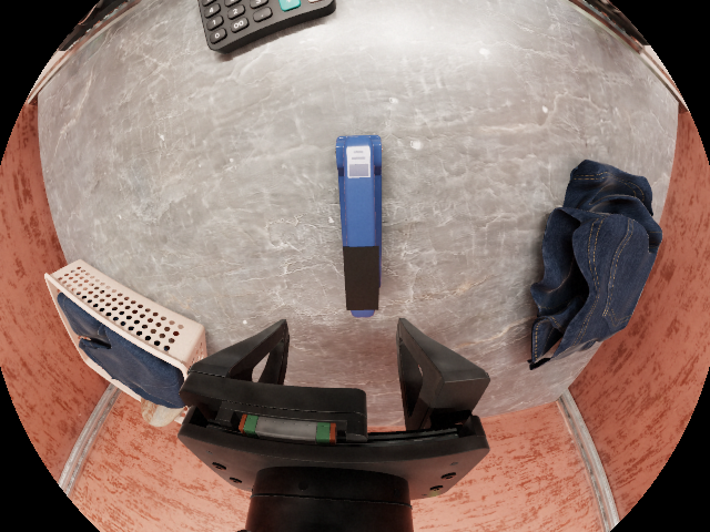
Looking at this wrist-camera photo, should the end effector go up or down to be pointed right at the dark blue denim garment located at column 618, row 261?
Up.
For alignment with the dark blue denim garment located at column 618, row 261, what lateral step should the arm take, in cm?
Right: 28.5 cm.
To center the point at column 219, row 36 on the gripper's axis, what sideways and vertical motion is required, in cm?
Left: 10.5 cm / up: 22.2 cm.
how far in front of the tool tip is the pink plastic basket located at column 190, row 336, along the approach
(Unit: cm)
9.0 cm.
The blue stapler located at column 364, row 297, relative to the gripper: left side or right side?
Right.
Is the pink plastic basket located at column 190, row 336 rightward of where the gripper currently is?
No.
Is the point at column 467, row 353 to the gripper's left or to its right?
Right.
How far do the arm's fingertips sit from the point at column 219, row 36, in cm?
25.6 cm.
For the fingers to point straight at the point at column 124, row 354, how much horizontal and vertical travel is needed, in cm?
Left: 31.8 cm / down: 11.2 cm.
